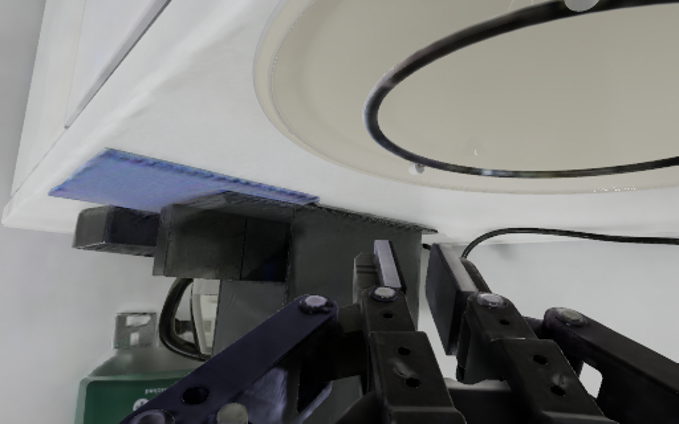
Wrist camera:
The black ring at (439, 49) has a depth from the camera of fourteen centimetres.
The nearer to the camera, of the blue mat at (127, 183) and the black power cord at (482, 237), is the blue mat.
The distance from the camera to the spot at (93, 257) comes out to one hundred one centimetres.
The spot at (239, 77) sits twenty centimetres from the camera.
